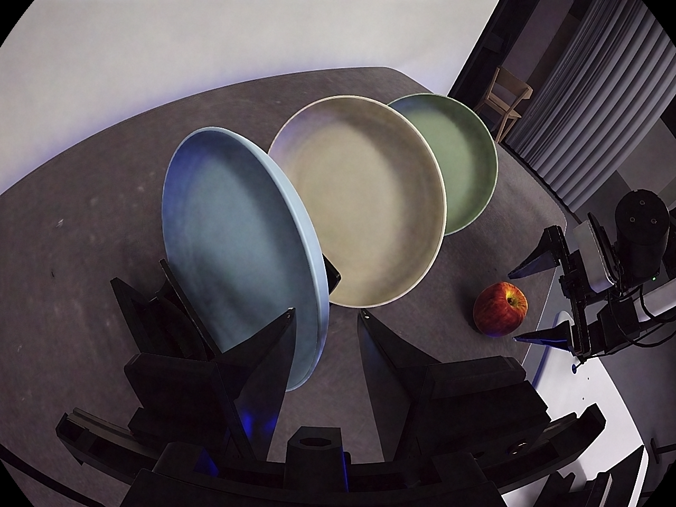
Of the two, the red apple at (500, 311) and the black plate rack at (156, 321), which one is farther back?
The red apple.
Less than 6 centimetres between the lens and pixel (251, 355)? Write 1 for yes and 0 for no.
0
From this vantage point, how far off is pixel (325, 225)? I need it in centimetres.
About 28.0 centimetres.
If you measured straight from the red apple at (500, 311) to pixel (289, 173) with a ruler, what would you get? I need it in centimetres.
About 29.3 centimetres.
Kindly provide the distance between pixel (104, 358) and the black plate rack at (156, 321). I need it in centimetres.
About 8.8 centimetres.
